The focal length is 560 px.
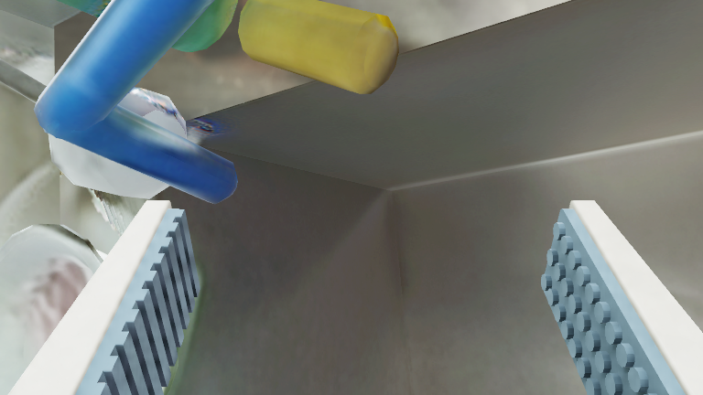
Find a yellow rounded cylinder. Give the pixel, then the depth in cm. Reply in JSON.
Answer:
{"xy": [336, 41], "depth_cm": 26.2}

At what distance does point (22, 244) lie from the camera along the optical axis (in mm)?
339

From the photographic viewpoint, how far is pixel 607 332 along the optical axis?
7.9cm

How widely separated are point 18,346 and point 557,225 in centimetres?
38.0

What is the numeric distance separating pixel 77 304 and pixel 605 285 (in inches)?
2.98

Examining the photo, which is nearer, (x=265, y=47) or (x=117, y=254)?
(x=117, y=254)

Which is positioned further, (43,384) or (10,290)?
(10,290)

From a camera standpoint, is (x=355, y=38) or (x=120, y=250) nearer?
(x=120, y=250)

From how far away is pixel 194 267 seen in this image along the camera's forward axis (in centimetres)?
10.5

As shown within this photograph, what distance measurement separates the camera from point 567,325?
3.71 inches

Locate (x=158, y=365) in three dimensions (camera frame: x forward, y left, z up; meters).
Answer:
(0.087, 0.030, -0.026)

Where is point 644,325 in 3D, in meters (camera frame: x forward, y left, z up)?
(0.075, -0.039, -0.017)

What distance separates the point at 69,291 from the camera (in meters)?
0.35

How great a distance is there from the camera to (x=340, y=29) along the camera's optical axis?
262 millimetres

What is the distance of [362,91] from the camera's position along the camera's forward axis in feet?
0.90

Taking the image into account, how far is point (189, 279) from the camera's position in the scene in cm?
10.2
